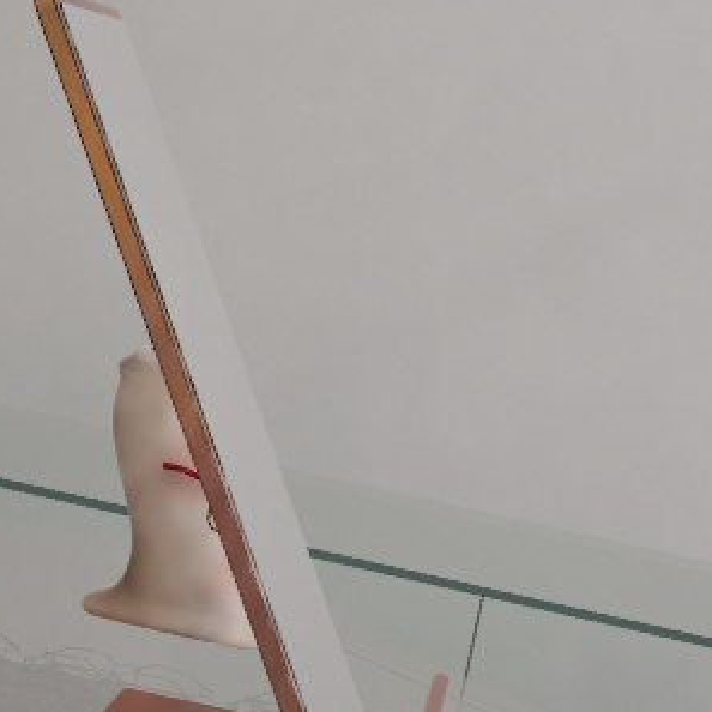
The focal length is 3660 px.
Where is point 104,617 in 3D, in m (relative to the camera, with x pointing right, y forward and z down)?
(-0.124, 1.800, 0.129)

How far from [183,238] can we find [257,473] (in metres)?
0.101

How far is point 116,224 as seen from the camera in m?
1.348

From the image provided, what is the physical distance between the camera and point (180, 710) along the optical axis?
1528mm

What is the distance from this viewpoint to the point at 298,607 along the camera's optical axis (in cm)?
144.2

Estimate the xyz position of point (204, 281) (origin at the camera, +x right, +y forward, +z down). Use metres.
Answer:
(-0.062, 1.504, -0.030)

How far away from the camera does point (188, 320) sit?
55.32 inches

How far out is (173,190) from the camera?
4.936 feet

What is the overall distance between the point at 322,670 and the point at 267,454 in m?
0.109

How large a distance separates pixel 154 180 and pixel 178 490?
36.6cm

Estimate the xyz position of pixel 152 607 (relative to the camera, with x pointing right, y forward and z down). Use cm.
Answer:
(-10.0, 179.6, 12.4)

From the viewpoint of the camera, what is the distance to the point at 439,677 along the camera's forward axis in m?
1.538

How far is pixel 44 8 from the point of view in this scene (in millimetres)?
1345

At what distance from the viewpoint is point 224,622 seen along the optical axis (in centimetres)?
179.1

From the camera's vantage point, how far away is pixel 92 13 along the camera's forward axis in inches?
56.49
